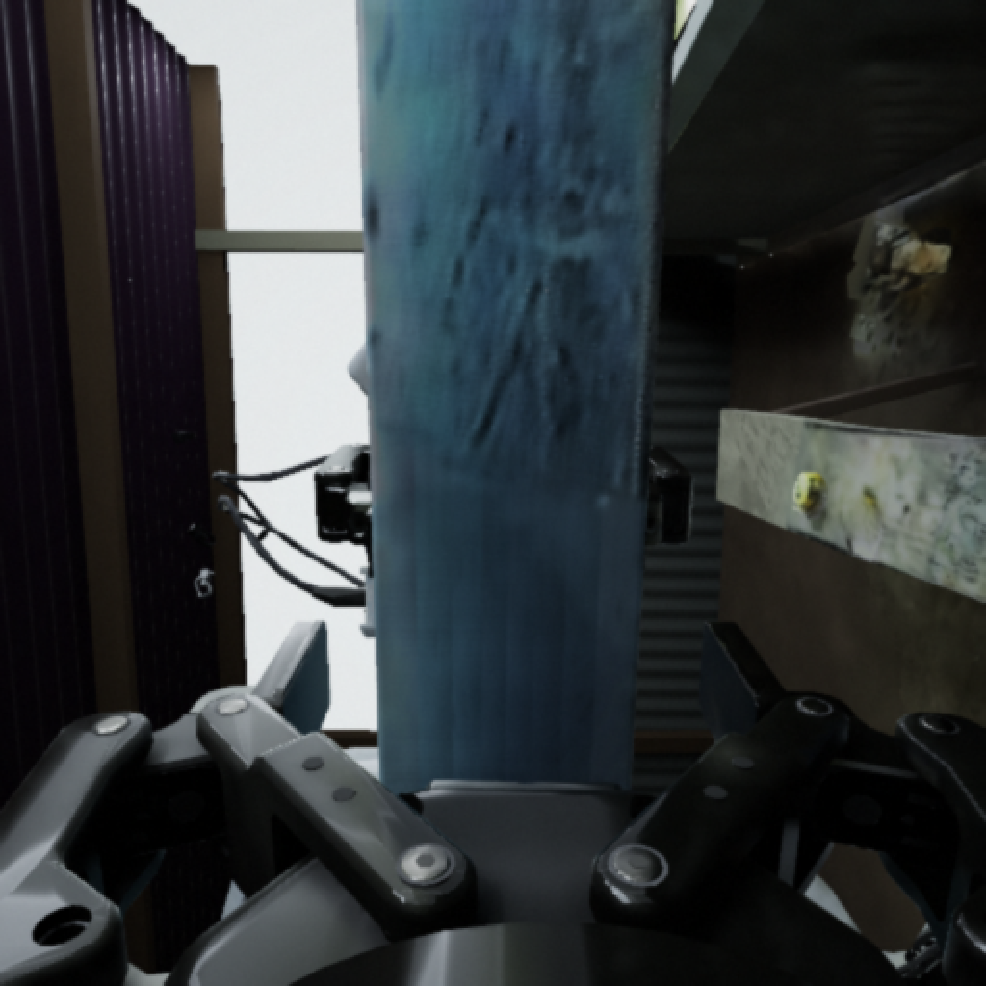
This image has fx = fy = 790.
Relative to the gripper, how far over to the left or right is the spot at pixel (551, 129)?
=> right 0.9 centimetres
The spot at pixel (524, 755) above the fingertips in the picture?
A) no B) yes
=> A
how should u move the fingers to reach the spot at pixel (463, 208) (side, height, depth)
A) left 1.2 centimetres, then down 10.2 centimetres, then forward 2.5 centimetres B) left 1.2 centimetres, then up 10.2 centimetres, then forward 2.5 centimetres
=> B
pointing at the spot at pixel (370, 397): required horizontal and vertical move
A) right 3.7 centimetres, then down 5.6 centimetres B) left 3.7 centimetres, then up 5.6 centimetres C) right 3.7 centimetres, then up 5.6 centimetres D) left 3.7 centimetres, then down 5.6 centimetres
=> B
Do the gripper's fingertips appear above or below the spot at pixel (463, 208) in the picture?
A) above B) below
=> B
